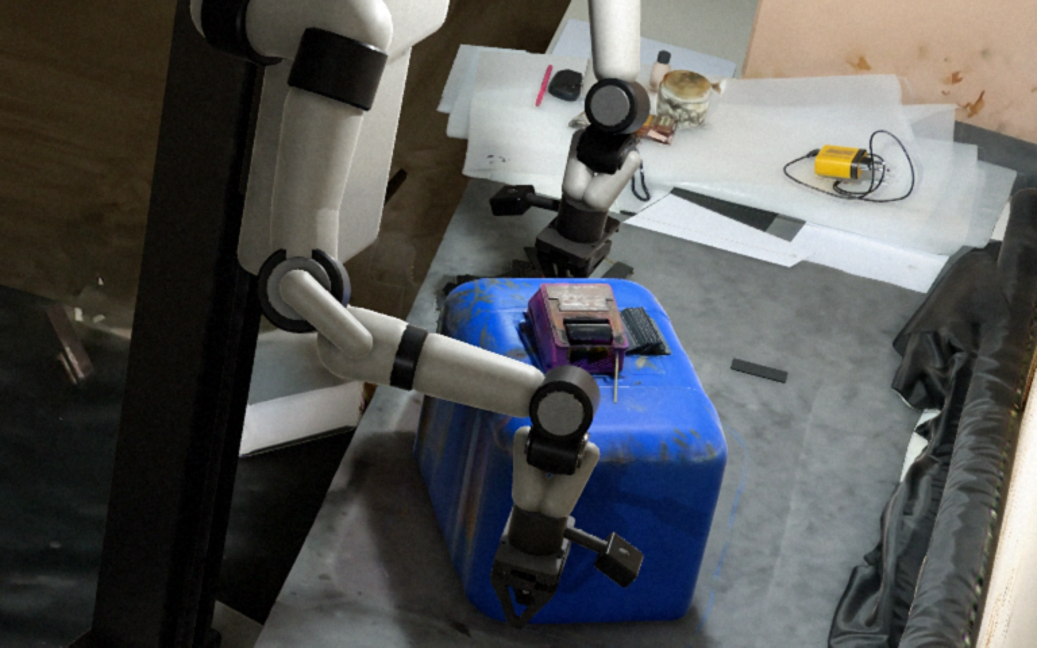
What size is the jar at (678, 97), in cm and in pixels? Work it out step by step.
Real size ≈ 6.9 cm
Opposite edges: (657, 91), (708, 106)
Size in the image = √((708 − 657)² + (106 − 91)²) = 53 px
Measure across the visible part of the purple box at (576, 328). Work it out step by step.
Real size ≈ 9.7 cm
Opposite edges: (533, 328), (623, 328)
Size in the image = 623 − 533 = 90 px
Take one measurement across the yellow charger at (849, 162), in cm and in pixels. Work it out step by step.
Real size ≈ 7.2 cm
Opposite edges: (815, 159), (870, 165)
Size in the image = √((870 − 815)² + (165 − 159)²) = 55 px
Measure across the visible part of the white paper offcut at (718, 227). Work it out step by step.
Real size ≈ 22.0 cm
Opposite edges: (646, 208), (813, 253)
Size in the image = √((813 − 646)² + (253 − 208)²) = 173 px
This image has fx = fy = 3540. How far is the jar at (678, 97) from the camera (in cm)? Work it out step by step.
Depth = focal length × real size ÷ size in the image = 3540 × 6.9 ÷ 53 = 460.9 cm
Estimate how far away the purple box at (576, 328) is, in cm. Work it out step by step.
Depth = focal length × real size ÷ size in the image = 3540 × 9.7 ÷ 90 = 381.5 cm
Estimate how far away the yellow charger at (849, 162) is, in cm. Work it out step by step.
Depth = focal length × real size ÷ size in the image = 3540 × 7.2 ÷ 55 = 463.4 cm
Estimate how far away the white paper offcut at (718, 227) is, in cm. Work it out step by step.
Depth = focal length × real size ÷ size in the image = 3540 × 22.0 ÷ 173 = 450.2 cm
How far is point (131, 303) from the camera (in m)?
5.380
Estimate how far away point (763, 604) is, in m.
3.862
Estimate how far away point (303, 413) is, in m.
5.114
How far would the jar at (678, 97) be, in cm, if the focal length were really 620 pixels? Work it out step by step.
Depth = focal length × real size ÷ size in the image = 620 × 6.9 ÷ 53 = 80.7 cm
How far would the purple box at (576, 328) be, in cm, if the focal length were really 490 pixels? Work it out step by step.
Depth = focal length × real size ÷ size in the image = 490 × 9.7 ÷ 90 = 52.8 cm
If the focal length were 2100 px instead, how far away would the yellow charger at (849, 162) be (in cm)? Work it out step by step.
Depth = focal length × real size ÷ size in the image = 2100 × 7.2 ÷ 55 = 274.9 cm
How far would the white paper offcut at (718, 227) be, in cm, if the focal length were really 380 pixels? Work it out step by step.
Depth = focal length × real size ÷ size in the image = 380 × 22.0 ÷ 173 = 48.3 cm
